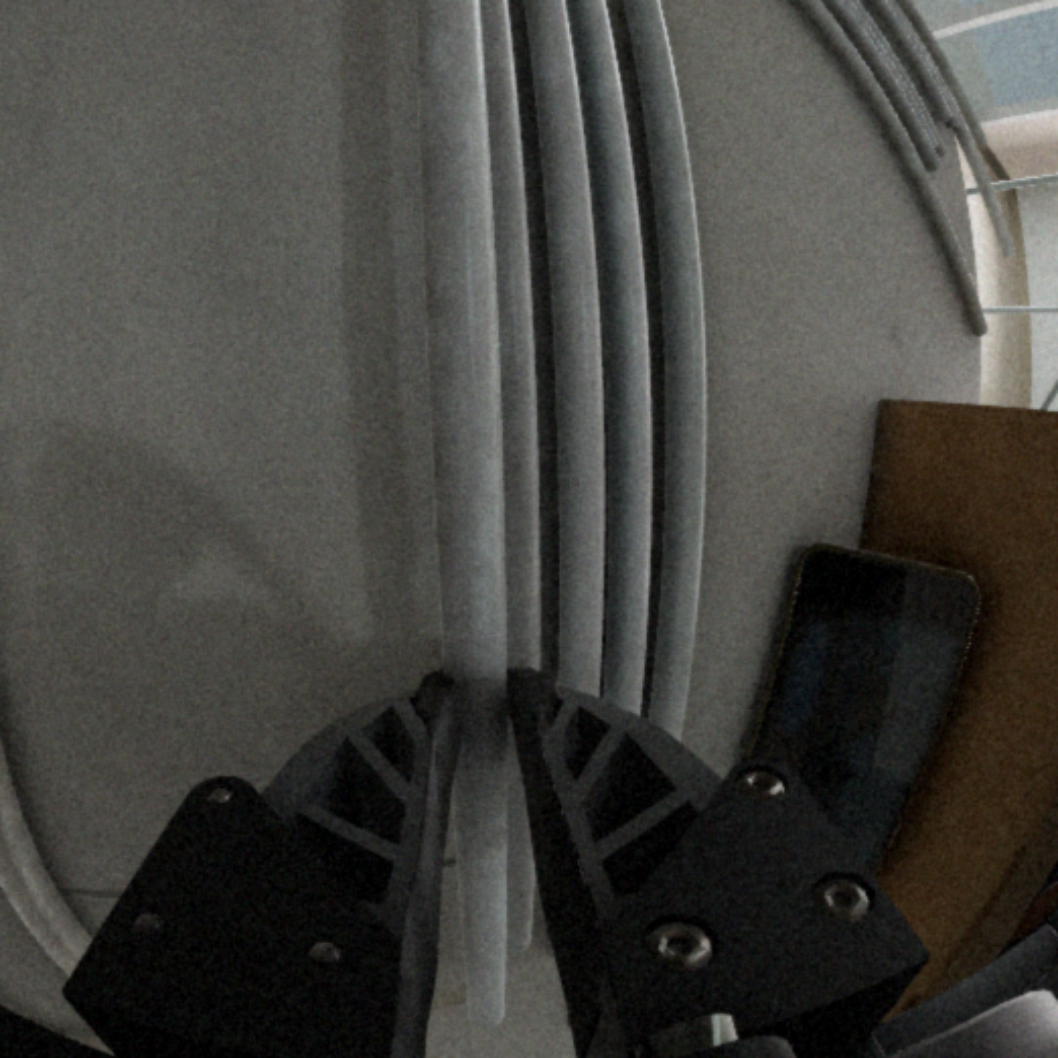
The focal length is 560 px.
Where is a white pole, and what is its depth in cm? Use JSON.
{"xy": [467, 521], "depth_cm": 9.1}
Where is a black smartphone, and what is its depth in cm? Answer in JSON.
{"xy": [874, 679], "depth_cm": 16.4}
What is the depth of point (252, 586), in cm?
12.5
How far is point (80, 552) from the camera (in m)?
0.109
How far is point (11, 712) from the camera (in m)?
0.107
